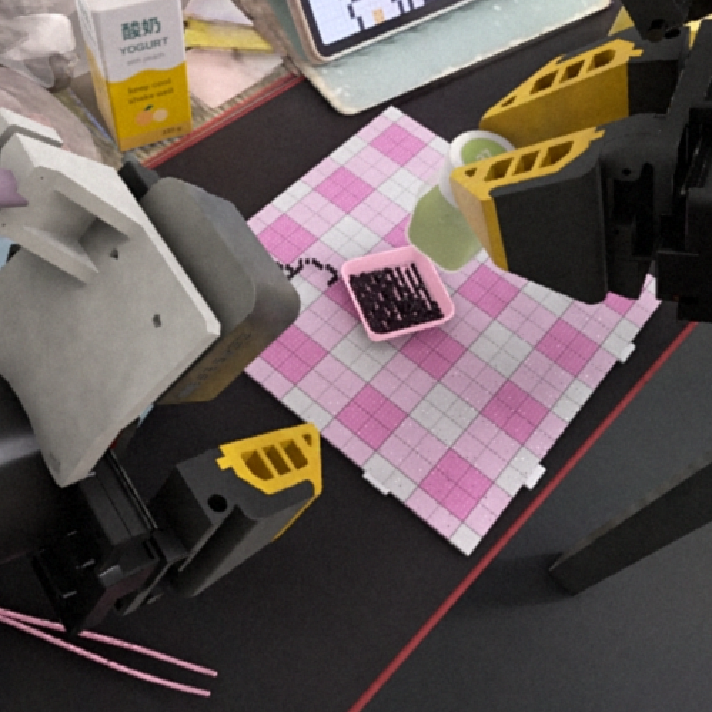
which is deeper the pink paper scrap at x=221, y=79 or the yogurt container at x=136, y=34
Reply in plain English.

Probably the pink paper scrap.

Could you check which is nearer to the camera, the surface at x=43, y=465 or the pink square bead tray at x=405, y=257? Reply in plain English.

The surface at x=43, y=465, it seems.

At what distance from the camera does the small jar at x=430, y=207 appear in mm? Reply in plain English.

Looks like 308 mm.

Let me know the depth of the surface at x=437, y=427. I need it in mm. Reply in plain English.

Close to 381 mm.

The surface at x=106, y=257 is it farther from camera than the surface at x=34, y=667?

no

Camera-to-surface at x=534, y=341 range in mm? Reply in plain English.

415 mm or so.

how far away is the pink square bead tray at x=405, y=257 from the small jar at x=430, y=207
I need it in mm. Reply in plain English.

About 116 mm.

